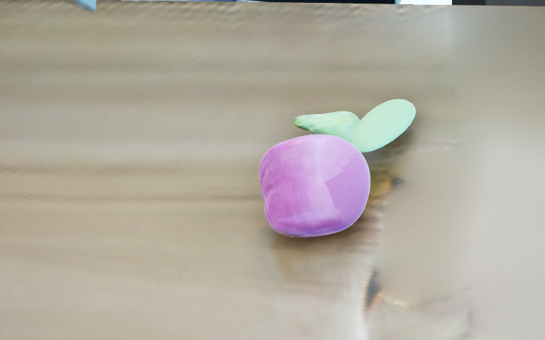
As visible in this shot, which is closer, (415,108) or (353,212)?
(353,212)

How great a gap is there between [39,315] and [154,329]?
59 millimetres

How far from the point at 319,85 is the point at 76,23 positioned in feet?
0.517

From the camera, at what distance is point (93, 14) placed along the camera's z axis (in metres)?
0.955

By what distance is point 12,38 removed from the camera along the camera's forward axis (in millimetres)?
950

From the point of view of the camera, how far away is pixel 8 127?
0.896 meters

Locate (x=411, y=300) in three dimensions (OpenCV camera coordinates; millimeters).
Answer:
(64, 60, 768)

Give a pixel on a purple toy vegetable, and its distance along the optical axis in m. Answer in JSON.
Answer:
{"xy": [333, 168], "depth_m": 0.776}

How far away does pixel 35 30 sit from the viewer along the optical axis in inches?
37.49

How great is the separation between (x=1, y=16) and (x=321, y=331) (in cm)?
31.8

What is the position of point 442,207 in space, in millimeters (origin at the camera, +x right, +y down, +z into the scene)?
(83, 18, 807)

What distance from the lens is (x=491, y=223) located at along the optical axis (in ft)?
2.607

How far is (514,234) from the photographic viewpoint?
0.788 meters

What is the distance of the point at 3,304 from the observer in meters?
0.803

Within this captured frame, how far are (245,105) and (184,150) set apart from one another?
0.143 feet

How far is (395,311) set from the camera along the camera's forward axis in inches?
30.10

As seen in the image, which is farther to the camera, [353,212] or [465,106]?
[465,106]

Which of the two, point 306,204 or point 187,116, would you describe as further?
point 187,116
